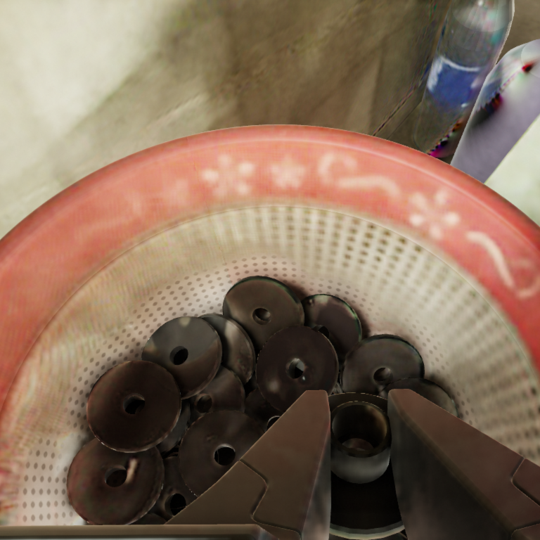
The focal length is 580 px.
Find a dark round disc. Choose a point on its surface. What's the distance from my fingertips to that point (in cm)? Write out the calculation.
Where the fingertips would meet: pixel (350, 416), depth ≈ 11.2 cm
Dark round disc: pixel (149, 385), depth ≈ 19.7 cm
Ahead = object depth − fingertip depth = 19.7 − 11.2 = 8.5 cm
Right of the fingertips ≈ -5.9 cm
Down from the fingertips ≈ 1.1 cm
Total distance = √(ahead² + right² + down²) = √(8.5² + (-5.9)² + 1.1²) = 10.4 cm
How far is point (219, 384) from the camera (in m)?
0.21
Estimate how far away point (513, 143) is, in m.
0.61
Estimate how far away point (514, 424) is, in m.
0.17
